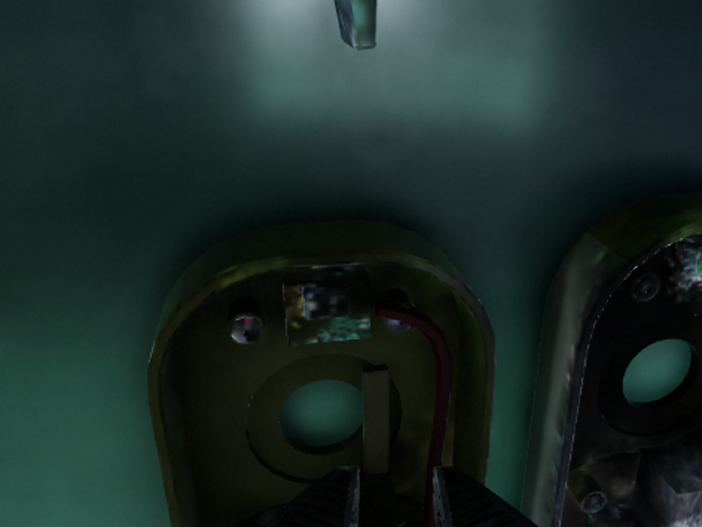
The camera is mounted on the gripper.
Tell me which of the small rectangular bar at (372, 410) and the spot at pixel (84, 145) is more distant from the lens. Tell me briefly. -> The small rectangular bar at (372, 410), I'd say.
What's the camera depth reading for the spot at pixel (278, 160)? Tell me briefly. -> 140 millimeters.
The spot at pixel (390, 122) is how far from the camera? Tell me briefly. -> The spot at pixel (390, 122) sits about 141 millimeters away.
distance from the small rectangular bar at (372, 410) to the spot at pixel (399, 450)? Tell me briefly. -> They're about 18 millimeters apart.
